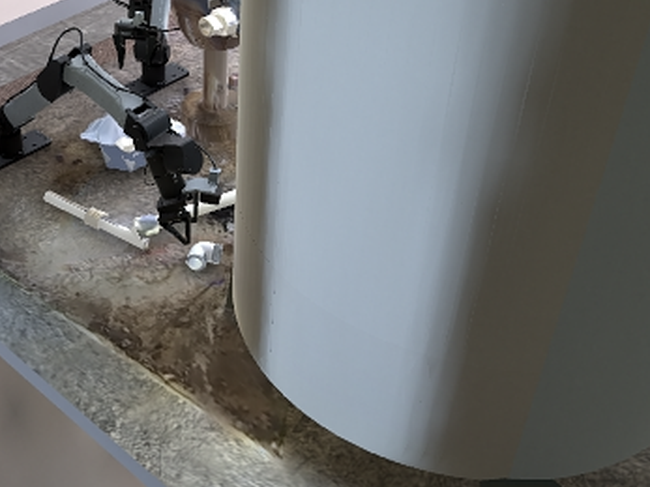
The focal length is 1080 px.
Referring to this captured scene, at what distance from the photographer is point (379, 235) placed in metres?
1.435

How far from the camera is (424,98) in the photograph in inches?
50.48

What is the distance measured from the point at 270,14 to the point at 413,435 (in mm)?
660

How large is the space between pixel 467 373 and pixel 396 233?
0.815 ft

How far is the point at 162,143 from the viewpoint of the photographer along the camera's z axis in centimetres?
214.8

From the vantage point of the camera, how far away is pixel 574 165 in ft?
4.239

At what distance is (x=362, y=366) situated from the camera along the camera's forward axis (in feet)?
5.232

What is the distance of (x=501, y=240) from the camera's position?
1.373m

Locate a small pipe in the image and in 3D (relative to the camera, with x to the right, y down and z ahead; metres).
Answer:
[143,231], at (-0.393, -0.027, 2.318)

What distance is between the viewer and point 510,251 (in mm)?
1382

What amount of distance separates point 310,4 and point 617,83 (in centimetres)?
37.0

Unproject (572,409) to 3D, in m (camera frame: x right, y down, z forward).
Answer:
(0.352, 0.238, 1.581)

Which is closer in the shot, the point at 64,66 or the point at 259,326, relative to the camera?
the point at 259,326

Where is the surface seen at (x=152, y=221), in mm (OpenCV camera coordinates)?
(-374, -47, 2330)

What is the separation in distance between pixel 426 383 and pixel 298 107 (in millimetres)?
439

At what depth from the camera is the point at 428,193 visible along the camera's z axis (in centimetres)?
136.0

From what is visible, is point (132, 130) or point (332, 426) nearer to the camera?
point (332, 426)

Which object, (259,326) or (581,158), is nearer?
(581,158)
